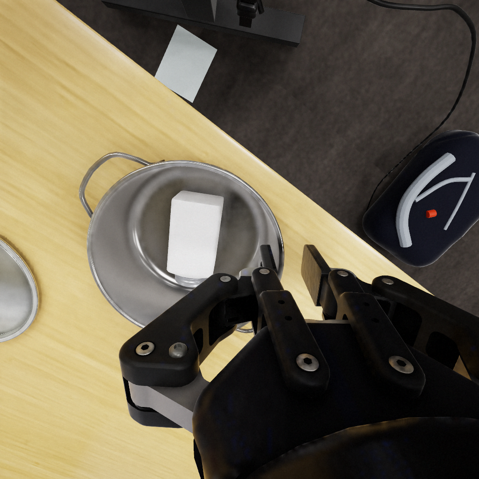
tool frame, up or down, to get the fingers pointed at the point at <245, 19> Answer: up
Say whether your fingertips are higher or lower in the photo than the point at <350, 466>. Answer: higher
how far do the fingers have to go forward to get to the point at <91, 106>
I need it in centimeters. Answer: 5.0 centimeters
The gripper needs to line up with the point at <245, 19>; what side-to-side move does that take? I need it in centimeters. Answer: 2.1 centimeters left
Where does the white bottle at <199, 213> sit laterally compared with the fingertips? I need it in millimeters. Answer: 56 millimeters left
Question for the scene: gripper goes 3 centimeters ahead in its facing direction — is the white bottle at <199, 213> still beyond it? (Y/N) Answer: N
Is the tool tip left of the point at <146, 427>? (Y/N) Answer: N
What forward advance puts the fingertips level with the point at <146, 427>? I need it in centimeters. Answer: 4.2 centimeters
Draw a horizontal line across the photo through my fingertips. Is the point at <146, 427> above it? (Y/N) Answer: N
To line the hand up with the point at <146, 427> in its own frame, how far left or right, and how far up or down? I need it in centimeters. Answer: 13.4 centimeters left; 23.0 centimeters down
